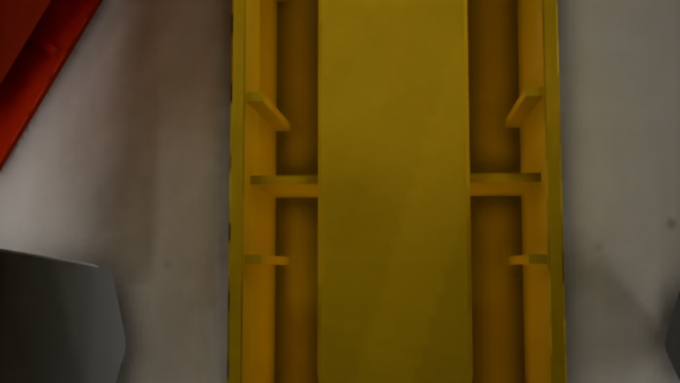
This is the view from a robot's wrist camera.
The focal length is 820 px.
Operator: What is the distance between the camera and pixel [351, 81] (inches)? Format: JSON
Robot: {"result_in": 3}
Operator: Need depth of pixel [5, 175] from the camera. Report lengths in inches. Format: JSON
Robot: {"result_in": 4}
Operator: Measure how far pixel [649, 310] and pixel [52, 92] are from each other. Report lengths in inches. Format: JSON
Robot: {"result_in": 3}
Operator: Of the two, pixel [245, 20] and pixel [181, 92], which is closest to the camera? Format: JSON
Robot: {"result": "pixel [245, 20]"}
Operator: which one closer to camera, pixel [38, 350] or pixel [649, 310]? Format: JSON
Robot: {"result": "pixel [38, 350]"}
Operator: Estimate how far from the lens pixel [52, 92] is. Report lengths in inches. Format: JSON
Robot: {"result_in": 4}
